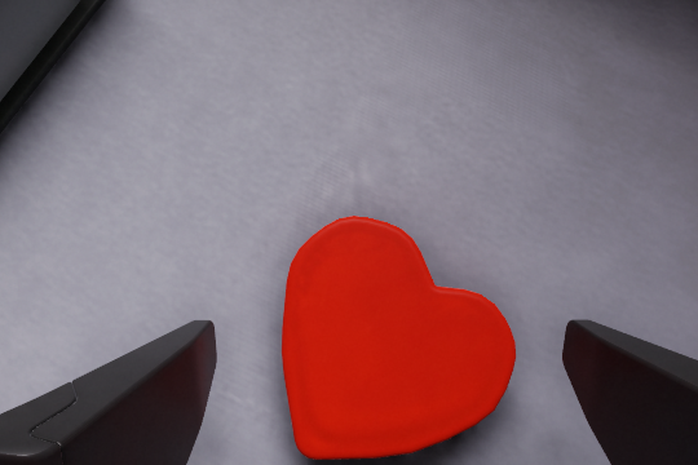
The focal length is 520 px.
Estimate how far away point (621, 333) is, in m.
0.098
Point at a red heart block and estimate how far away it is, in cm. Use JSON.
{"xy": [392, 371], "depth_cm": 11.8}
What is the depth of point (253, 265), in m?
0.138
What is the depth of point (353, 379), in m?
0.117
